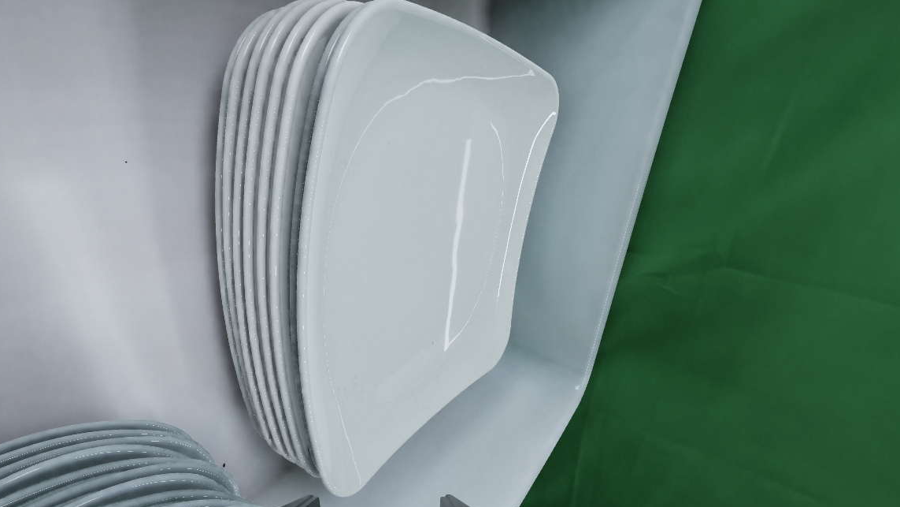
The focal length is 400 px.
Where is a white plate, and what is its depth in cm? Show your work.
Pixel: (423, 102)
Endpoints: (353, 493), (457, 20)
Apparent size = √((457 - 353)² + (493 - 20)²) = 484 px
Real size ≈ 24.3 cm
Depth = focal length · real size / apparent size = 400 · 24.3 / 484 = 20.1 cm
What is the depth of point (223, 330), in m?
0.222
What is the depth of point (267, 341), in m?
0.181
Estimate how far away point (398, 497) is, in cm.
29.1
